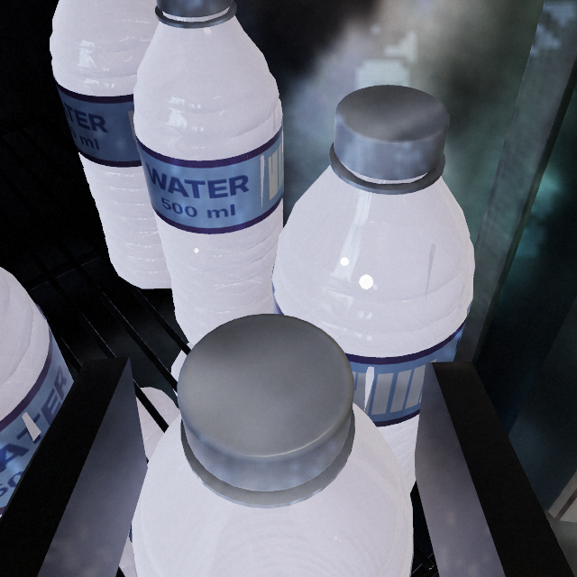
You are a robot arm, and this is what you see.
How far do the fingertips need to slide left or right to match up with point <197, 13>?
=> Left 30 mm.
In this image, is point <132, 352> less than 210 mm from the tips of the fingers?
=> No.
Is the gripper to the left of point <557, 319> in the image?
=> Yes.
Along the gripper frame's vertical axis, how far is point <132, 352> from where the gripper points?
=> Down 198 mm.
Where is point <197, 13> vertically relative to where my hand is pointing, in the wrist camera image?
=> Up 49 mm.
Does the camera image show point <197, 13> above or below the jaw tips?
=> Above.
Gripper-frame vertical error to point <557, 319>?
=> Down 53 mm.
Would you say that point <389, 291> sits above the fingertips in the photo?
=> Yes.
